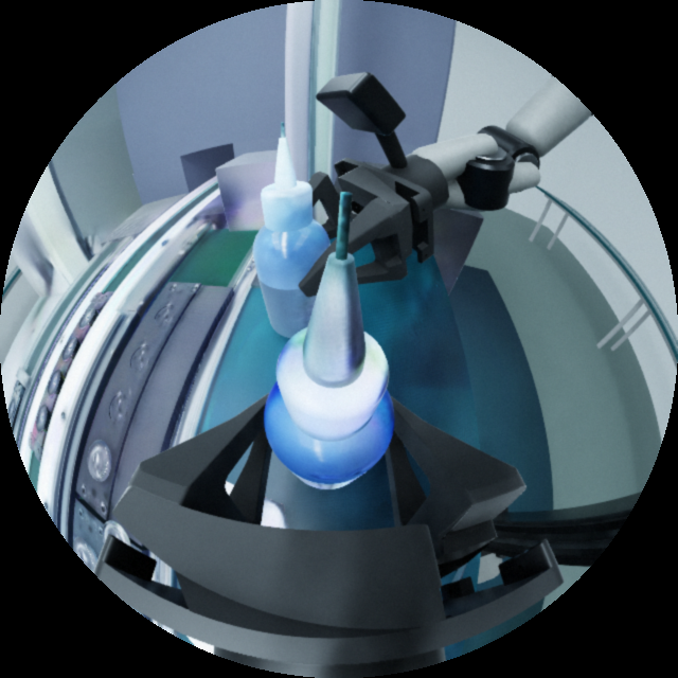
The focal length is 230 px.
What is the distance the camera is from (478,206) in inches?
6.36

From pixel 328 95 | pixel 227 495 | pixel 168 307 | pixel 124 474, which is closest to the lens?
pixel 227 495

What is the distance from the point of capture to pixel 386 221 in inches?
4.77

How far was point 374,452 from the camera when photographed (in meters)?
0.08

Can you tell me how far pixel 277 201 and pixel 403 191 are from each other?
0.272 feet

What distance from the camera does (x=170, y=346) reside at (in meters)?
0.19

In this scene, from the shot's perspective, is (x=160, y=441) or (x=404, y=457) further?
(x=160, y=441)

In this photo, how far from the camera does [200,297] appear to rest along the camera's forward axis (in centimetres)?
22.4

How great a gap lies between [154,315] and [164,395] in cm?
10.5

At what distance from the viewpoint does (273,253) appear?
0.14 metres

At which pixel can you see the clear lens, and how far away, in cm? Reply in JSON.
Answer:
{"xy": [102, 457], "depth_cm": 10.5}

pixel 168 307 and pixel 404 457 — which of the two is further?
pixel 168 307

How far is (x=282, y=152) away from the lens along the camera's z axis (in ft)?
0.33

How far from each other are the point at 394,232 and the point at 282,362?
0.360 feet

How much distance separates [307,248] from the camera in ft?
0.45

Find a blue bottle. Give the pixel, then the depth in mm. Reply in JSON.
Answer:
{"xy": [325, 466], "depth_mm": 72}

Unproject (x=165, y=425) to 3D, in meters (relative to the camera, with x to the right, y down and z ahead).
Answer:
(-0.139, 0.070, 0.143)

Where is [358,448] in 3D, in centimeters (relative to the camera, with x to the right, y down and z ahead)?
(0.7, 3.7, 7.4)

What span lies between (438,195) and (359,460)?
18.9 centimetres
